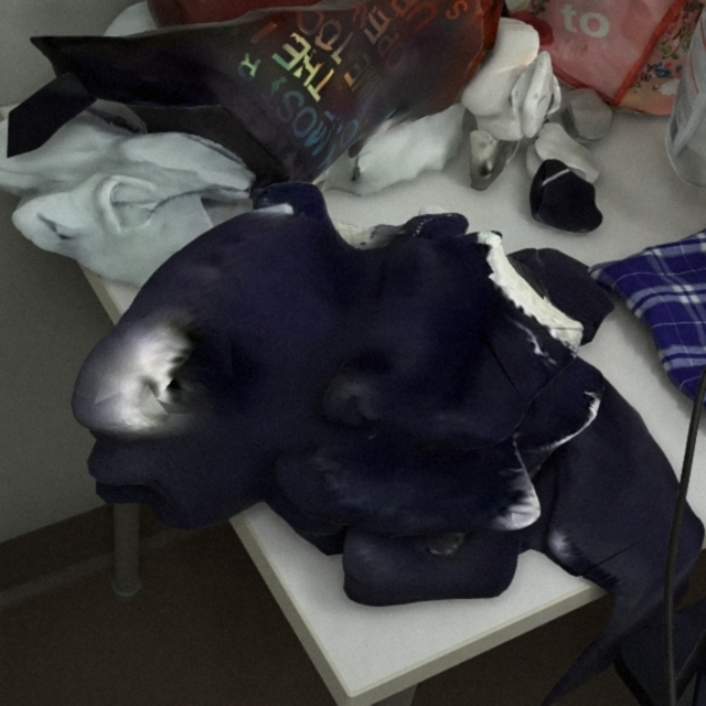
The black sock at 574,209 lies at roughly 1352 millimeters from the camera.
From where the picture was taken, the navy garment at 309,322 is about 1068 millimeters away.
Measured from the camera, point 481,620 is 1038 millimeters away.
